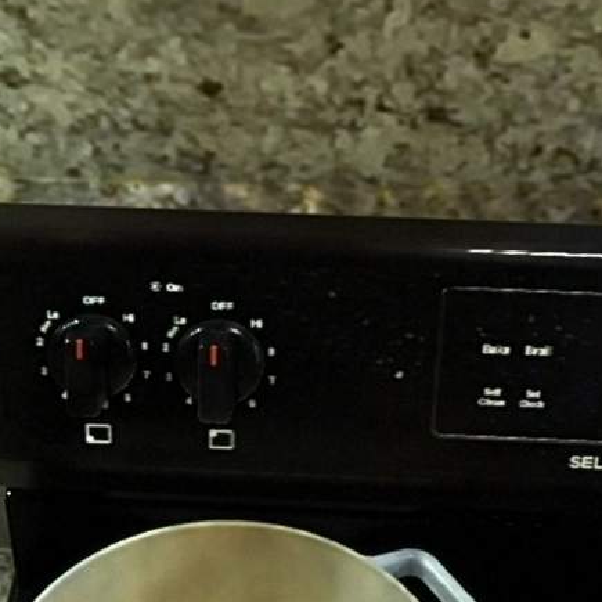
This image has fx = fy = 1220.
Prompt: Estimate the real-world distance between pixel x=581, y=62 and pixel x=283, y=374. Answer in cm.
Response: 24.4

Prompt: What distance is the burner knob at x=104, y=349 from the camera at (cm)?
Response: 66.9

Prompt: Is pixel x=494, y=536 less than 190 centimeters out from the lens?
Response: Yes.

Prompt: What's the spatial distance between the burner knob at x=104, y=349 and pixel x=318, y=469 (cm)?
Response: 14.6

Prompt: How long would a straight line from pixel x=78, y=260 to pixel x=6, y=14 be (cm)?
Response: 14.8

